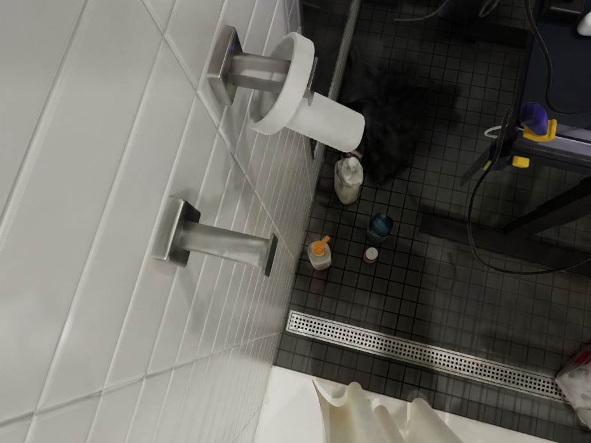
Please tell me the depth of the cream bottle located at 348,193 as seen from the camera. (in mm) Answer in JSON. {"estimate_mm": 1462}
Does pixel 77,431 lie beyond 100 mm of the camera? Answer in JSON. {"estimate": true}
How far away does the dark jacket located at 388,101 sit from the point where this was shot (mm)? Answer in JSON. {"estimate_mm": 1579}
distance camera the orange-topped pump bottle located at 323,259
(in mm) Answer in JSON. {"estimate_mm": 1352}
